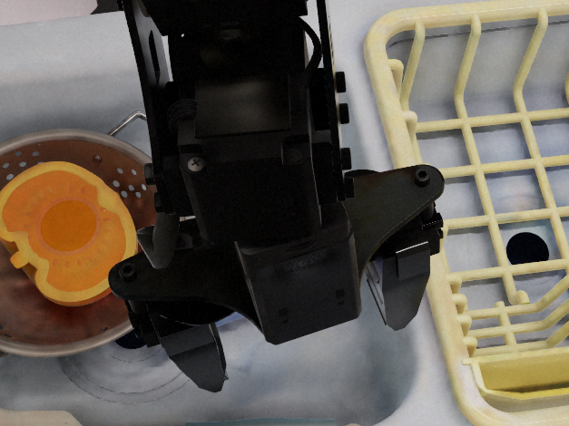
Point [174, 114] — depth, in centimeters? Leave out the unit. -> 27.8
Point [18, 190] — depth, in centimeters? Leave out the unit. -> 48.4
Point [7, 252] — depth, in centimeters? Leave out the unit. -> 50.2
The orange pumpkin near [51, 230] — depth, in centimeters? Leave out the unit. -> 47.6
